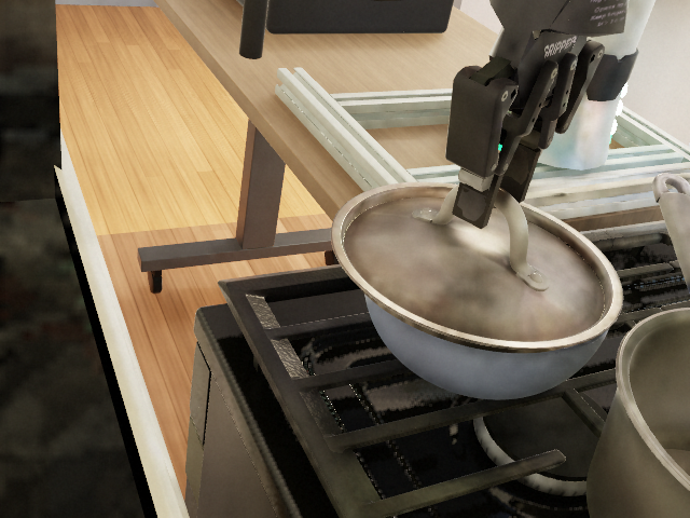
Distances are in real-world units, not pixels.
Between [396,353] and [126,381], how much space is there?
17.1cm

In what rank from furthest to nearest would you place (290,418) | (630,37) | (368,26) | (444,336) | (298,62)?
(368,26)
(298,62)
(630,37)
(290,418)
(444,336)

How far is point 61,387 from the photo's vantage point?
1.685ft

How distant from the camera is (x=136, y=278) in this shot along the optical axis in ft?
6.783

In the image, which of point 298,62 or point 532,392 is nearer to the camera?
point 532,392

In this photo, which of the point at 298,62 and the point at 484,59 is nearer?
the point at 298,62

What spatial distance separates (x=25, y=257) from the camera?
0.618 metres

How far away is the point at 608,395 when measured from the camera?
64.3 centimetres

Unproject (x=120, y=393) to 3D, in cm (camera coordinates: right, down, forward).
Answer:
(-13.7, 8.2, 47.7)

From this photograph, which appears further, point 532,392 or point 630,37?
point 630,37

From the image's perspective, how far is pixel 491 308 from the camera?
1.532ft

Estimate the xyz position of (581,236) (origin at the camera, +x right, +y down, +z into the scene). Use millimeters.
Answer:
(171, -16, 564)

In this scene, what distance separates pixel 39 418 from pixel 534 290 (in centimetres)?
32.0

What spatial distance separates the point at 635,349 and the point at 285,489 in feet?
0.732

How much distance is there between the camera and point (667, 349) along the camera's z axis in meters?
0.474

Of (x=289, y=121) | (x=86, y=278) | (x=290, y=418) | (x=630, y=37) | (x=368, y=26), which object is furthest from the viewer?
(x=368, y=26)

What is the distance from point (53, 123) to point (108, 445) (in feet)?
0.987

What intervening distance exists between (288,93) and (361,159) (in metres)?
0.231

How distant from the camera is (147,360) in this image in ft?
5.991

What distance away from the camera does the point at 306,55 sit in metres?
1.244

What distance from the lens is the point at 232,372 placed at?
1.817 ft

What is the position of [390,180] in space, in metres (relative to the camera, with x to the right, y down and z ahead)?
(0.051, -0.087, 0.865)

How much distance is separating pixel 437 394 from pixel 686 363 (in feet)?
0.625
